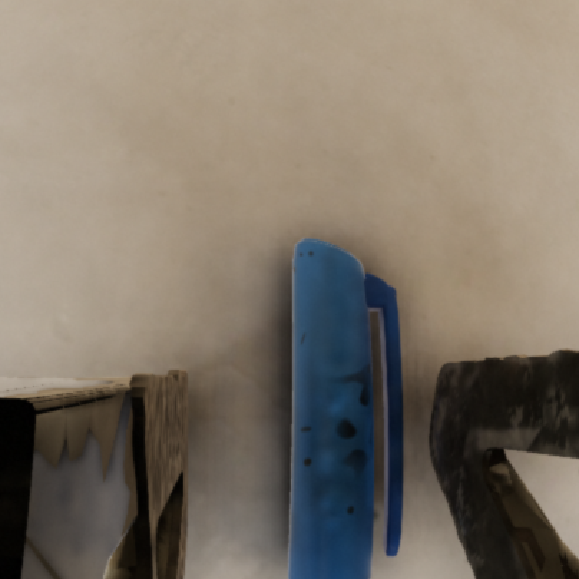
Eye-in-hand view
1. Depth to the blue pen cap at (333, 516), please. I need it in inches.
3.0
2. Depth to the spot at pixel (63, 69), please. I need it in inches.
3.6
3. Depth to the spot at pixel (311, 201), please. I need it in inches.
4.0
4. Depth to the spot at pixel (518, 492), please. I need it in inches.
2.8
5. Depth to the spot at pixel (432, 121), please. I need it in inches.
4.4
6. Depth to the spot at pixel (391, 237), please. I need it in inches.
4.1
